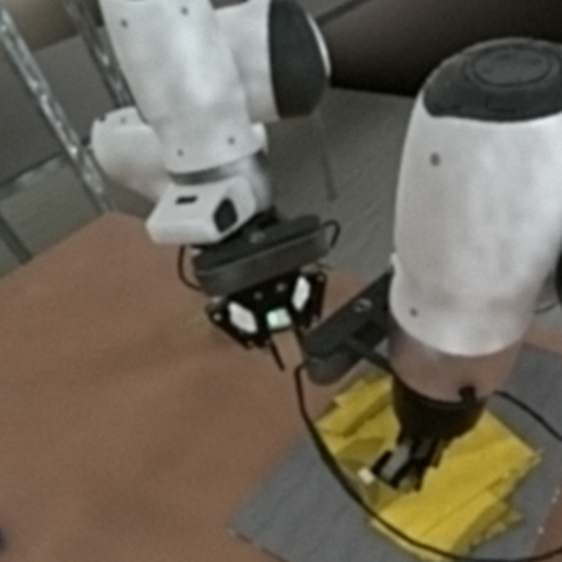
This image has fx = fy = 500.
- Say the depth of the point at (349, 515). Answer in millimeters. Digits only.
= 593
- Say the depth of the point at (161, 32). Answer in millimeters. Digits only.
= 465
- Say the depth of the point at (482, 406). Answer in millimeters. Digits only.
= 326
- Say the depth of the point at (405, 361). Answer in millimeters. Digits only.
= 301
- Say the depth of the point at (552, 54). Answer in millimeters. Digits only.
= 216
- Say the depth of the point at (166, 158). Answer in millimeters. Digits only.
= 519
